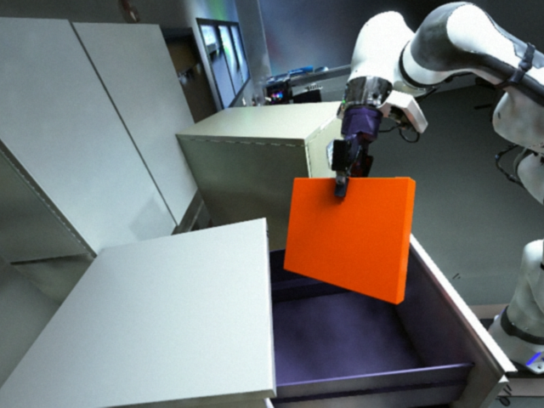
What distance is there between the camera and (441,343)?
48.4cm

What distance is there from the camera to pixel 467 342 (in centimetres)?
40.0

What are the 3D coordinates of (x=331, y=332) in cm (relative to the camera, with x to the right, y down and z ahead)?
(16.2, 35.2, 68.7)

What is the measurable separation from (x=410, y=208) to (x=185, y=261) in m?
0.48

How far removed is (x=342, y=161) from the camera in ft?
1.52

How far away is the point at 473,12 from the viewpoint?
14.74 inches

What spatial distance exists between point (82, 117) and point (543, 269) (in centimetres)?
127.4

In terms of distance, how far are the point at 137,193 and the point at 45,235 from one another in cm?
28.5

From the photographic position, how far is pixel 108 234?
2.328 ft

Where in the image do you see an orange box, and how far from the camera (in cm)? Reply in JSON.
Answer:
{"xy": [358, 226], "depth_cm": 47.0}

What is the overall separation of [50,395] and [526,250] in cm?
117.5

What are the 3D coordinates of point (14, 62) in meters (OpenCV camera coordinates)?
(-0.560, -0.308, 0.517)

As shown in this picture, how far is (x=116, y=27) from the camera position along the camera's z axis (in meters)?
0.85

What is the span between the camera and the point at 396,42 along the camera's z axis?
46.9cm

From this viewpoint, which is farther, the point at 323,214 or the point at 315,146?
the point at 315,146

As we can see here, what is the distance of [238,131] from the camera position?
0.99 meters

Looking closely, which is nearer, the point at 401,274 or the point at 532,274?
the point at 401,274

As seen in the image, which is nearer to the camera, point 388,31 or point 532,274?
point 388,31
